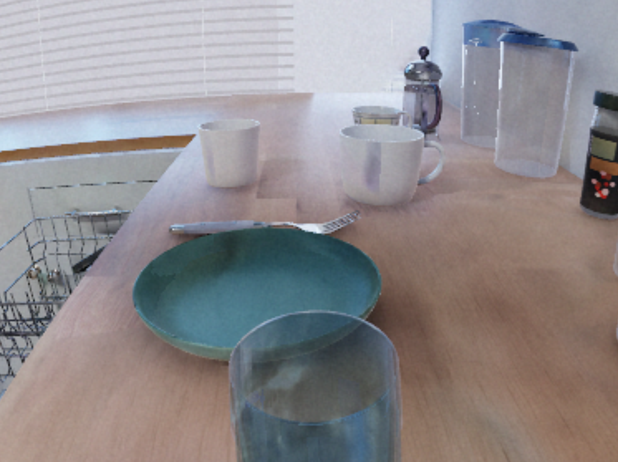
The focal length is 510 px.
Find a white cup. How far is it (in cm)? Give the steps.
Location: (237, 168)
Edges: (202, 154), (258, 154)
Span in pixels = 258 - 202 = 56 px
Actual span ≈ 7.4 cm
Distance = focal length · actual span / span in pixels = 510 · 7.4 / 56 = 67.4 cm
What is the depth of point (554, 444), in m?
0.255
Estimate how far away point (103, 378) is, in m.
0.310
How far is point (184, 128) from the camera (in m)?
1.065
